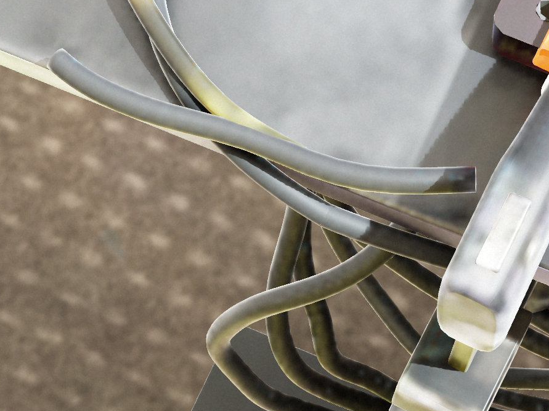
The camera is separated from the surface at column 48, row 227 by 1.36 m.
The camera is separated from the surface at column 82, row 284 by 1.35 m.
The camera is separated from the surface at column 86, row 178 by 1.37 m.
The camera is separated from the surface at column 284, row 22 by 0.60 m.
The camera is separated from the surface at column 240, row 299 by 1.34 m.
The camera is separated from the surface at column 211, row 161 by 1.37 m.
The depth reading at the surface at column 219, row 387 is 1.24 m.
